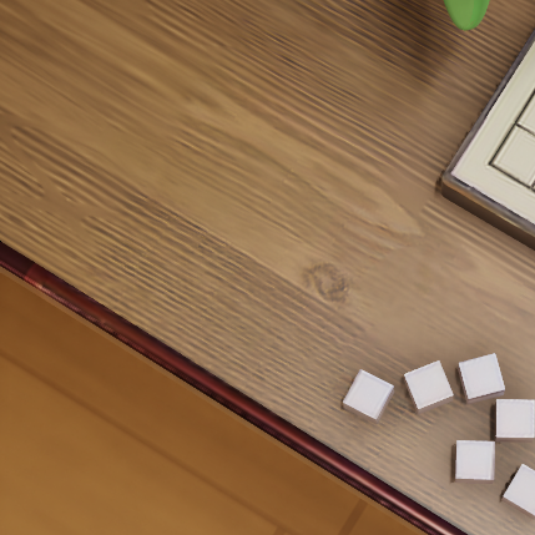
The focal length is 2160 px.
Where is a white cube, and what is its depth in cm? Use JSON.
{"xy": [369, 392], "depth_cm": 60.6}
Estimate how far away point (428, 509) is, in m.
0.610
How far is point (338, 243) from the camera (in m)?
0.625
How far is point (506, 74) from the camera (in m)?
0.618
